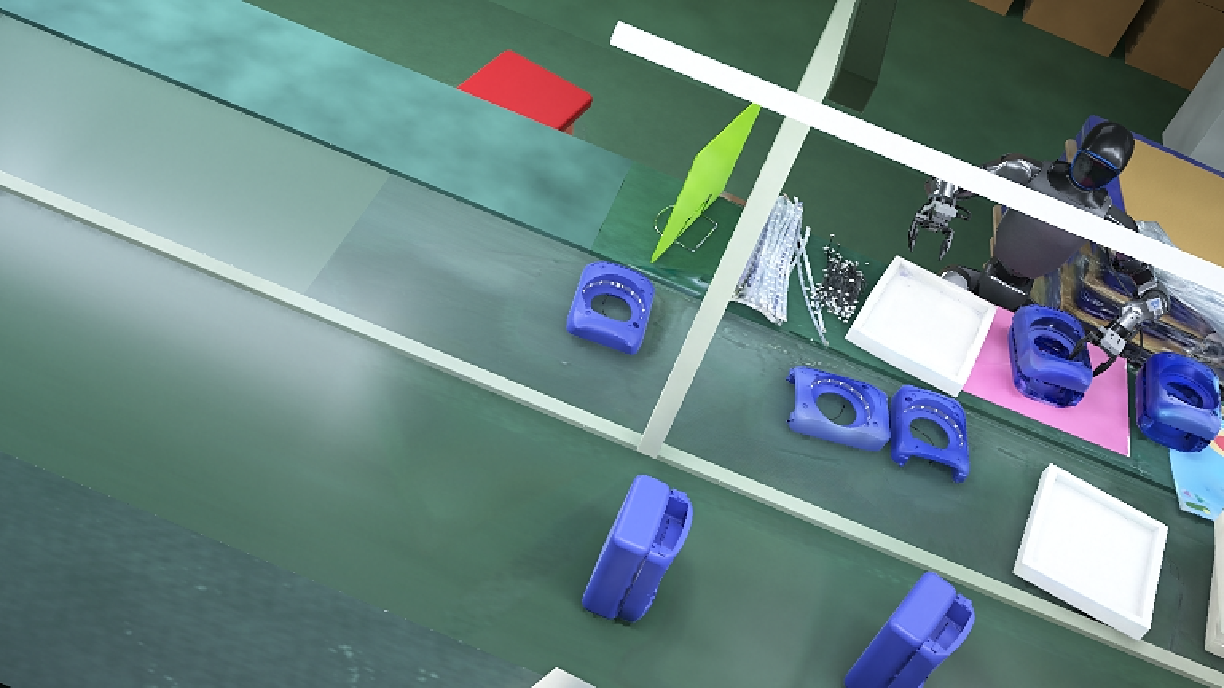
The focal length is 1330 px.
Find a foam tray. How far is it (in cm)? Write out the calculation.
Position in the image: (1082, 543)
Edges: (1029, 517), (1156, 586)
Span in pixels = sqrt((1156 - 1029)^2 + (586 - 517)^2) = 145 px
Physical span ≈ 29.2 cm
Distance = focal length * physical span / span in pixels = 1330 * 29.2 / 145 = 267.8 cm
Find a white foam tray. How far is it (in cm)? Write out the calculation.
Position in the image: (926, 328)
Edges: (868, 296), (978, 352)
Span in pixels = sqrt((978 - 868)^2 + (352 - 296)^2) = 123 px
Physical span ≈ 29.0 cm
Distance = focal length * physical span / span in pixels = 1330 * 29.0 / 123 = 313.6 cm
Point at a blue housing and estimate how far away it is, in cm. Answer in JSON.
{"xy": [1028, 330], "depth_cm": 321.2}
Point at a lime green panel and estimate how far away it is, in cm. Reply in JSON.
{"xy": [695, 196], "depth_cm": 313.5}
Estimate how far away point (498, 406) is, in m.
2.703
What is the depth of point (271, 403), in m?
2.548
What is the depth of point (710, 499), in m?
2.689
